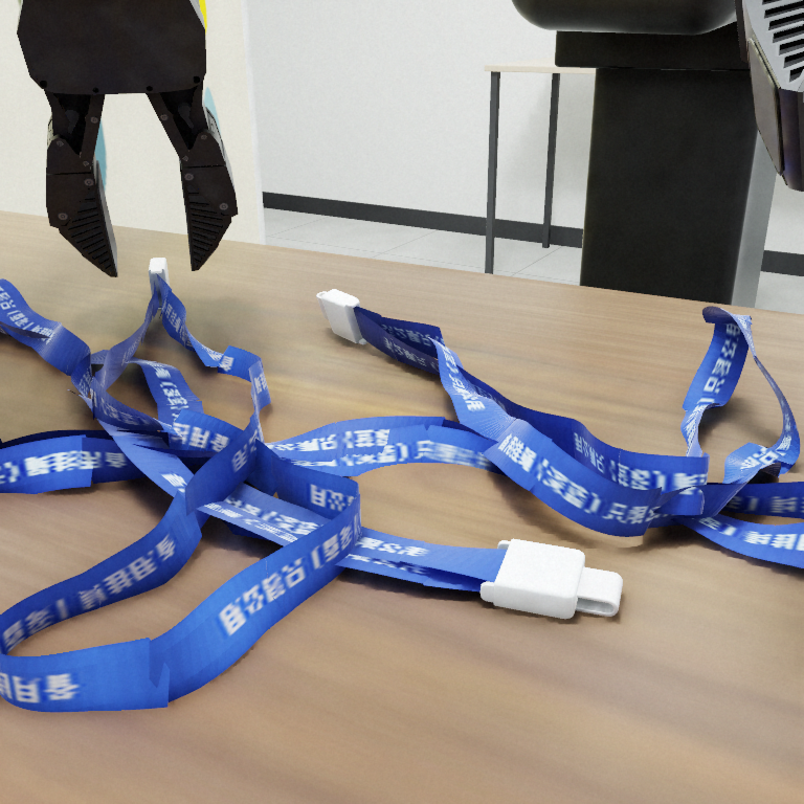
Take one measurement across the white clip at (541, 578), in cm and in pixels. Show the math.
True size ≈ 3.7 cm
Edges: (499, 570), (620, 593)
Size in pixels = sqrt((620 - 499)^2 + (593 - 570)^2) = 123 px
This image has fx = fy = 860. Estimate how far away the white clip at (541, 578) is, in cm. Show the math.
Distance from the camera = focal length * true size / size in pixels = 860 * 3.7 / 123 = 25.9 cm
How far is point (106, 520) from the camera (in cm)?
31.0
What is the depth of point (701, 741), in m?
0.213
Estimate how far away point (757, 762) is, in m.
0.207
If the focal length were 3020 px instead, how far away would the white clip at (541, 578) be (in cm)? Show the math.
Distance from the camera = focal length * true size / size in pixels = 3020 * 3.7 / 123 = 90.8 cm
